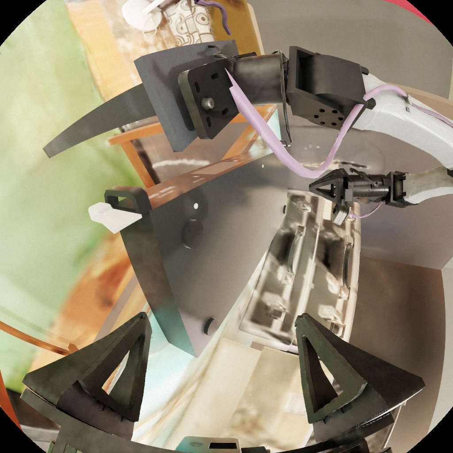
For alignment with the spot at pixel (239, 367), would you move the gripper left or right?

From what I can see, right.

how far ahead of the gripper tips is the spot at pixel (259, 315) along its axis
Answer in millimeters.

Roughly 262 millimeters.

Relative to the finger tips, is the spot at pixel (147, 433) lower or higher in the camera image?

In the camera image, the spot at pixel (147, 433) appears lower than the finger tips.

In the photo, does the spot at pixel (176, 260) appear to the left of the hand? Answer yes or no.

yes

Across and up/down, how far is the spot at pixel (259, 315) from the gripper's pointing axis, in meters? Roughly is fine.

The gripper should go 0.09 meters right and 0.30 meters down.

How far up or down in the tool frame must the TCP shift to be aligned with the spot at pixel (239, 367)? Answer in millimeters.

For the arm to point straight at the spot at pixel (239, 367), its up/down shift in the tool frame is 280 millimeters down.

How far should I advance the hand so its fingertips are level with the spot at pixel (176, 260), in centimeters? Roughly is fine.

About 4 centimeters, forward only.

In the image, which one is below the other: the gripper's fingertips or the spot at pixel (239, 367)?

In the image, the spot at pixel (239, 367) is below the gripper's fingertips.

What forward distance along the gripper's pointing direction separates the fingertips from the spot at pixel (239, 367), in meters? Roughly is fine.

The spot at pixel (239, 367): 0.11 meters.

